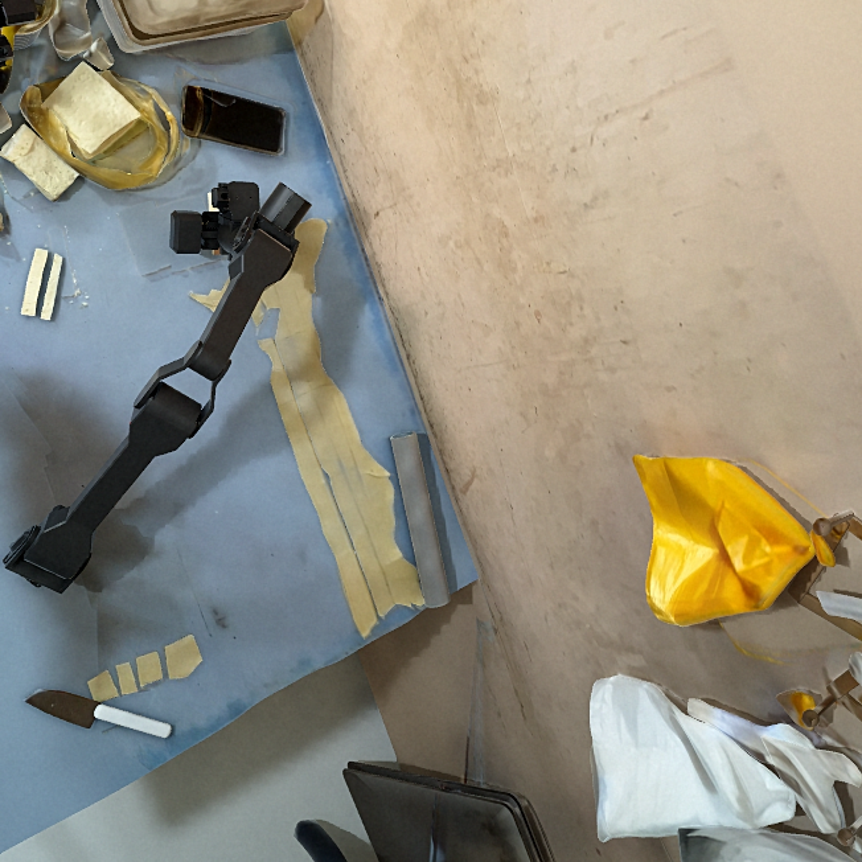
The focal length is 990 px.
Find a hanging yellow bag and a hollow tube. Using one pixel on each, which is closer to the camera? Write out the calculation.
Hanging yellow bag: at (710, 575), depth: about 116.7 cm
Hollow tube: at (438, 596), depth: about 173.0 cm
Depths: 116.7 < 173.0
Closer: hanging yellow bag
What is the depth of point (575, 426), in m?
1.42
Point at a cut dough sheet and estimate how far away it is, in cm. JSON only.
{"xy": [295, 336], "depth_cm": 167.1}
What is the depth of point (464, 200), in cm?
145.1
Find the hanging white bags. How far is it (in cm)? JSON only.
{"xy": [688, 796], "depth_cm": 137.2}
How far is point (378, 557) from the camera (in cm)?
172.3
